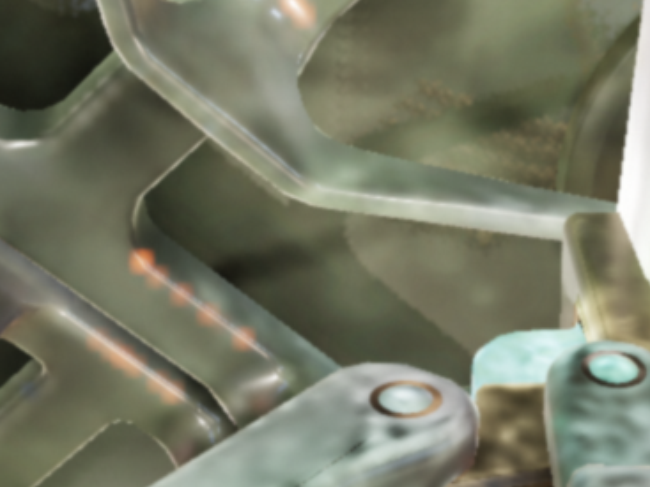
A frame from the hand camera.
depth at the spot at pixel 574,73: 278 mm
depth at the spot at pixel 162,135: 258 mm
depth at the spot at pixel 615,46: 273 mm
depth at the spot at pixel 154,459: 342 mm
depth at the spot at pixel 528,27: 273 mm
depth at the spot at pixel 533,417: 129 mm
